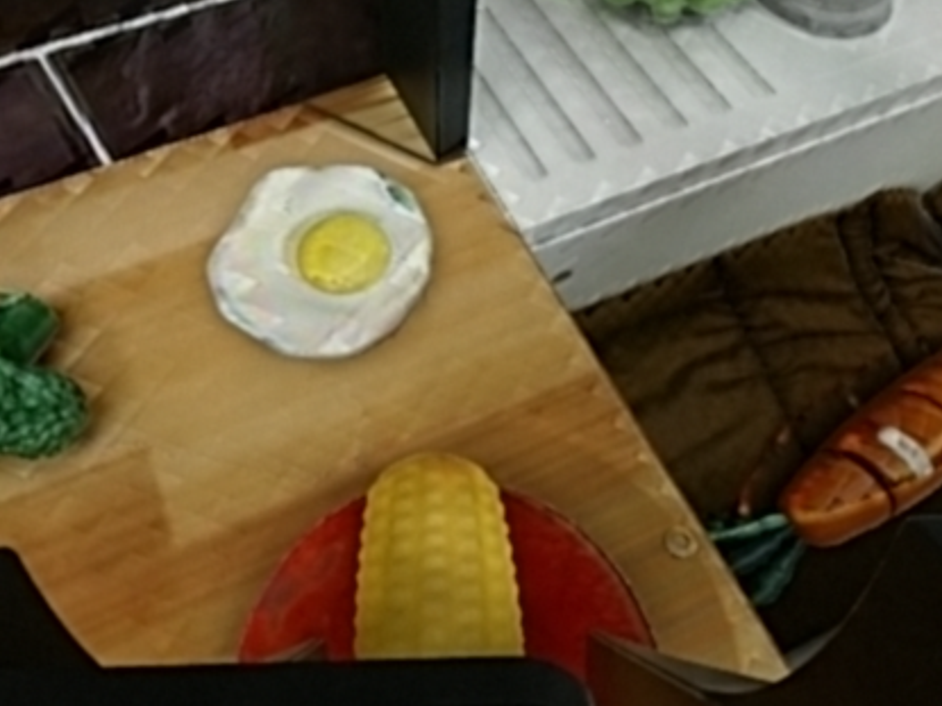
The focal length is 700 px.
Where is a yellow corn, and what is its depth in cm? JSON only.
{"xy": [409, 534], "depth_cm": 14.7}
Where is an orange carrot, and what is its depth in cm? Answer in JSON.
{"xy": [854, 480], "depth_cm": 27.4}
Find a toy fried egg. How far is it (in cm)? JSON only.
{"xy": [303, 284], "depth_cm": 21.2}
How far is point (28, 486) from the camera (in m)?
0.190
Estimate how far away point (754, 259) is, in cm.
31.1
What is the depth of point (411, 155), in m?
0.243
